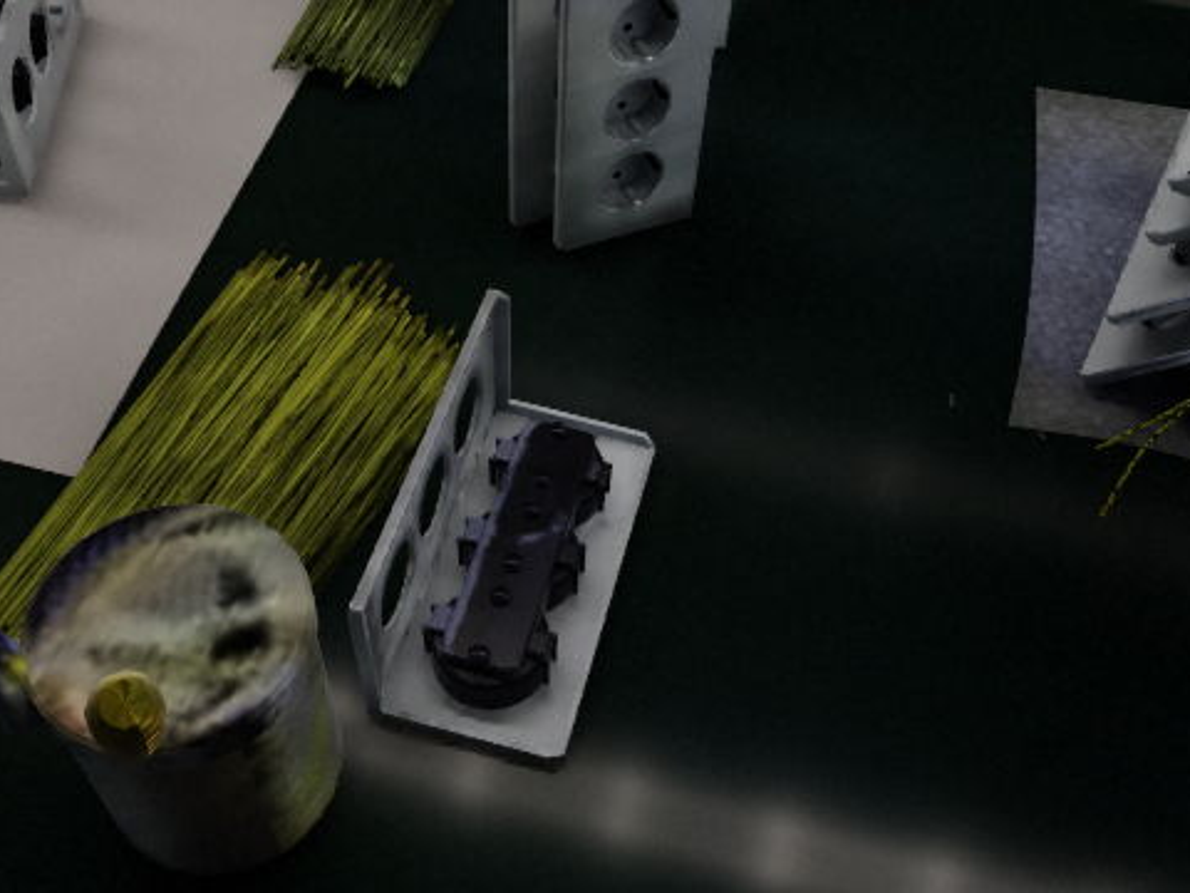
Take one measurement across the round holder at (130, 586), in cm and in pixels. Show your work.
Physical span ≈ 14.8 cm
Edges: (67, 550), (316, 820)
Span in the image = √((316 - 67)² + (820 - 550)²) = 367 px
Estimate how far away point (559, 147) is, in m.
0.686
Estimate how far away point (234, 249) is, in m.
0.751
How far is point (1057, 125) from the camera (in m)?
0.820
